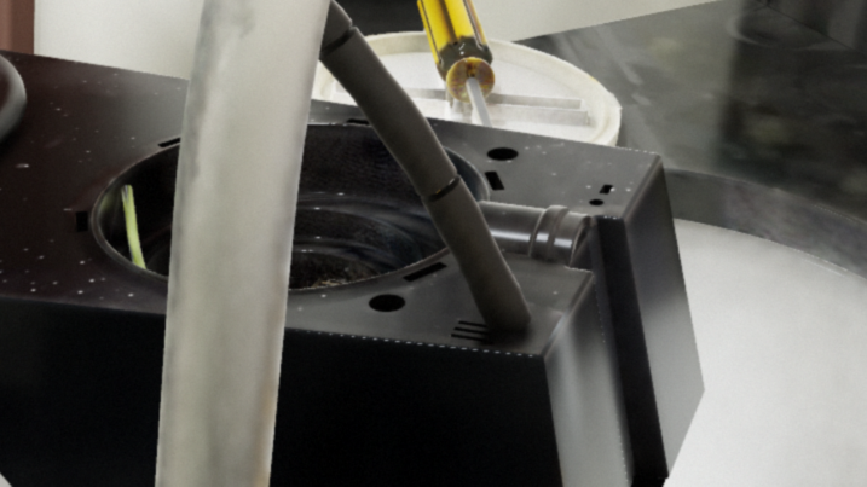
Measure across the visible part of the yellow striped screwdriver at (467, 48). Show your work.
True size ≈ 2.2 cm
Opposite edges: (434, 60), (488, 42)
Apparent size = √((488 − 434)² + (60 − 42)²) = 57 px
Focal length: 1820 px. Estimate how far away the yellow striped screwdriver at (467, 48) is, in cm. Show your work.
Depth = focal length × true size / apparent size = 1820 × 2.2 / 57 = 70.2 cm
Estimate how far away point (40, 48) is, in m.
1.53
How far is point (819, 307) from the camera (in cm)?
65.7
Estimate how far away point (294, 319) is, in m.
0.44
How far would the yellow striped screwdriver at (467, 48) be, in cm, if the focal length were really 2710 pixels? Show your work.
Depth = focal length × true size / apparent size = 2710 × 2.2 / 57 = 104.6 cm
